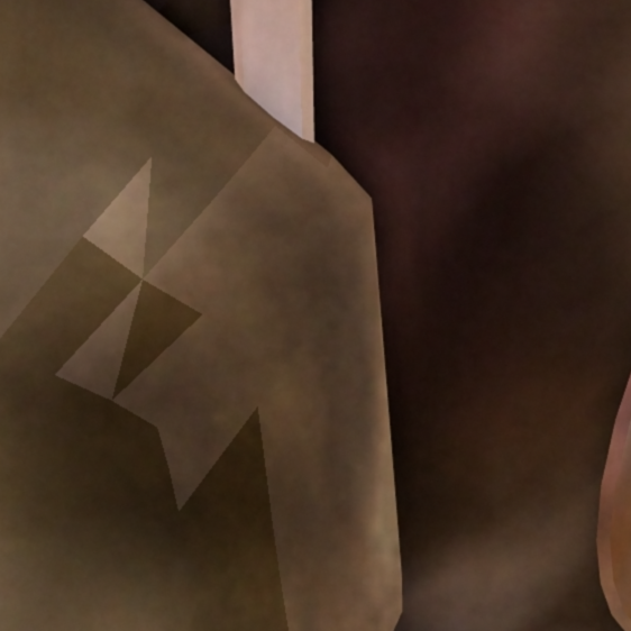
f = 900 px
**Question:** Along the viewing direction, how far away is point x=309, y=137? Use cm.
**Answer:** Approx. 6.9 cm.

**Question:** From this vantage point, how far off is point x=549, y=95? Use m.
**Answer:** Approx. 0.070 m.

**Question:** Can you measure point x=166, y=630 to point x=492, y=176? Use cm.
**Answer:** Approx. 4.3 cm.

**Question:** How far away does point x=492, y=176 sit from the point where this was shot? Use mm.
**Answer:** Approx. 73 mm.

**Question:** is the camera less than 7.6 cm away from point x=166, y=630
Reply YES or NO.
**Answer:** YES.

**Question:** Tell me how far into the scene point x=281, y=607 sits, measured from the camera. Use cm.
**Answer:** Approx. 5.6 cm.

